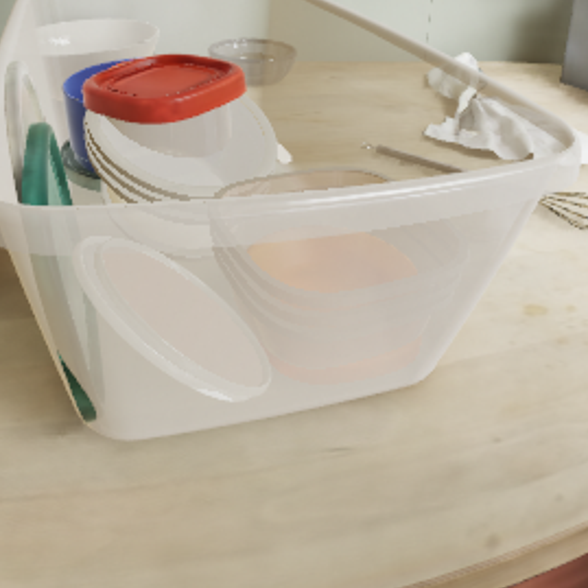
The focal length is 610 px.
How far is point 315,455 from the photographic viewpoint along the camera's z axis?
0.700 ft

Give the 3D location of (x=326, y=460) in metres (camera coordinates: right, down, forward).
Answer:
(0.013, 0.059, 0.212)

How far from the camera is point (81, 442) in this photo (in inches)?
8.11

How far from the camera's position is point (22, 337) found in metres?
0.25

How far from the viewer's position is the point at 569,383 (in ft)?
0.82

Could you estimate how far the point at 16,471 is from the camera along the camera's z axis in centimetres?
19.1

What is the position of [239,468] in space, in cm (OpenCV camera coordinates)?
(-1.8, 6.1, 20.6)

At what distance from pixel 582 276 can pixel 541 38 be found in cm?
50.6

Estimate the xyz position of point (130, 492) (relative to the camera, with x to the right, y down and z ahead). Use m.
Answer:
(-0.053, 0.068, 0.192)

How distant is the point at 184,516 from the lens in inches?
7.38

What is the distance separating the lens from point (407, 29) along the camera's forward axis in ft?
2.06

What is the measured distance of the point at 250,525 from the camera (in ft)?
0.62

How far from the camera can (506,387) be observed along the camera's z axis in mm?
247
